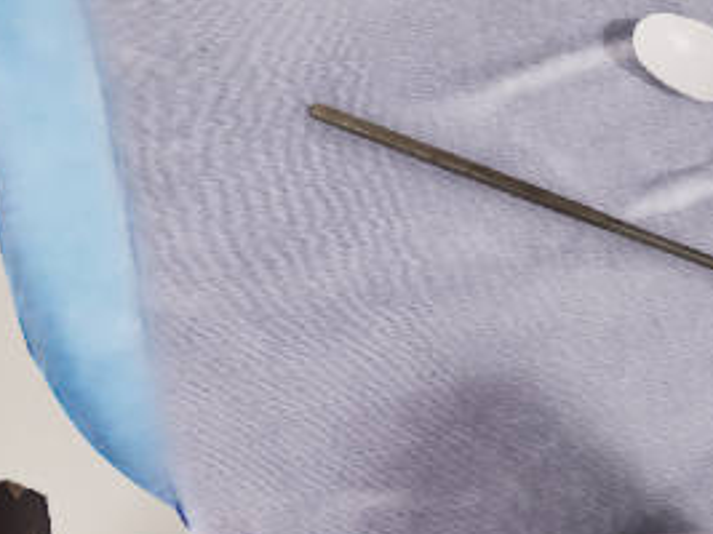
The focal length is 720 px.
Give me the direct distance from the spot at pixel <655, 46> to the spot at pixel <618, 225>. [millimetres] Number only.

87

Find the depth of the spot at pixel <337, 110>. [millimetres] Number only.

309

Could you estimate how far the spot at pixel <618, 225> is from the camera? [millimetres] Number only.

305

